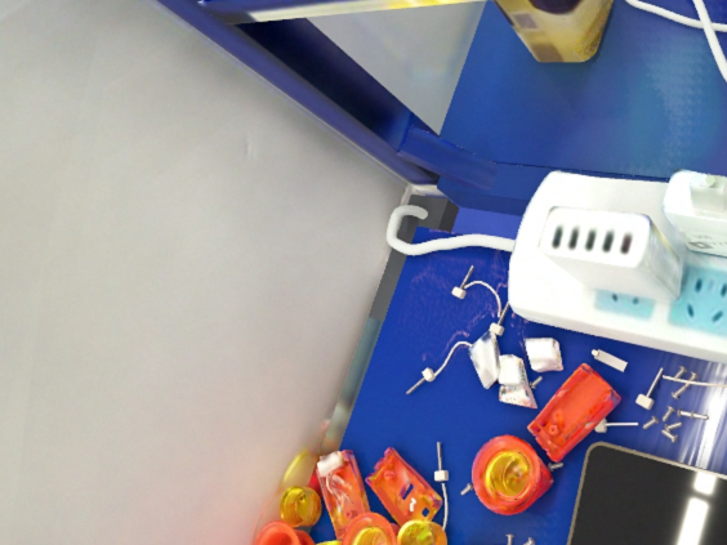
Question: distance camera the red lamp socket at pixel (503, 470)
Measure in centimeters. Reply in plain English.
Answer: The depth is 39.8cm.

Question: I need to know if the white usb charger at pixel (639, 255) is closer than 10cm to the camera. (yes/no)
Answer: no

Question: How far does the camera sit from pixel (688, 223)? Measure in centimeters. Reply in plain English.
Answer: I'd estimate 30.4cm.

